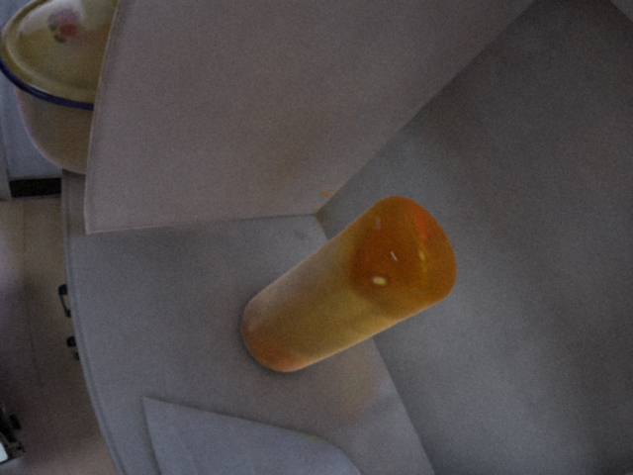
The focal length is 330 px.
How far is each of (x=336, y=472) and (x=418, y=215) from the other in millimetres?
244

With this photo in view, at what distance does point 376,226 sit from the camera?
0.172 meters

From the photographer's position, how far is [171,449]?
194 millimetres

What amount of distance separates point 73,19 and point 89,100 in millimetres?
102

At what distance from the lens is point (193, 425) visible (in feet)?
0.705

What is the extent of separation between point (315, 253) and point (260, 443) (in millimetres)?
167

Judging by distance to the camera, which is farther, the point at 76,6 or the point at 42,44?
the point at 76,6

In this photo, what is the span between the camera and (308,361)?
0.253 metres

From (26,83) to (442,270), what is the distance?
299 millimetres

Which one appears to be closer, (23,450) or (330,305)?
(330,305)

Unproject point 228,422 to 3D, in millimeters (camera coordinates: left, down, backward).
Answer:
(71, 149, -231)

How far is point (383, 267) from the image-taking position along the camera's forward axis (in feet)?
0.543

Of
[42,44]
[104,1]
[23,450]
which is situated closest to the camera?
[42,44]

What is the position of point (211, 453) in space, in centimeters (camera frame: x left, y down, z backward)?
(8.2, 16.8, -20.9)

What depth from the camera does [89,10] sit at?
0.622ft

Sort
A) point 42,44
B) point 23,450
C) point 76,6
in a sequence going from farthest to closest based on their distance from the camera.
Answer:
point 23,450 > point 76,6 > point 42,44

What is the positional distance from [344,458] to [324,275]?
200 mm

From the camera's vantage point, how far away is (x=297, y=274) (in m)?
0.229

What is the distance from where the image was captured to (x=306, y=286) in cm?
21.3

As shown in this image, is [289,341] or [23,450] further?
[23,450]

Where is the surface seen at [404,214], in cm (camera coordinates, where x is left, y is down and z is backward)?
(-5.0, -1.3, -18.3)

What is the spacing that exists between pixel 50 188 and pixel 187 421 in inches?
49.27

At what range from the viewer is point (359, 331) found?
20.1 cm
